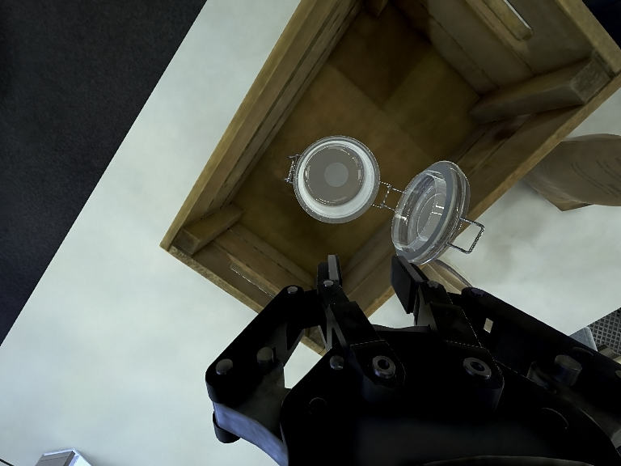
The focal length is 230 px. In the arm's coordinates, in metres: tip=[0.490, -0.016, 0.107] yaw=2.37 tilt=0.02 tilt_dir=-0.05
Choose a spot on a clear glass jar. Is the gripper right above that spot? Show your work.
Clear glass jar: pixel (331, 176)
Going straight down, the gripper lands at: (343, 207)
Error right in the picture ≈ -0.018 m
Error up in the picture ≈ 0.046 m
Picture right, in the arm's axes = (cos(yaw), sin(yaw)) = (cos(2.37), sin(2.37)) = (-0.717, 0.697)
Picture up, in the arm's axes = (-sin(yaw), cos(yaw)) = (-0.697, -0.717)
Move = error right × picture right + error up × picture up = -0.018 × (-0.717, 0.697) + 0.046 × (-0.697, -0.717) = (-0.019, -0.046) m
Target = tip + move = (0.490, -0.016) + (-0.019, -0.046) = (0.471, -0.062) m
Length of the move = √((-0.019)² + (-0.046)²) = 0.050 m
Lined up (within 0.02 m)? 0.050 ≥ 0.02, so no
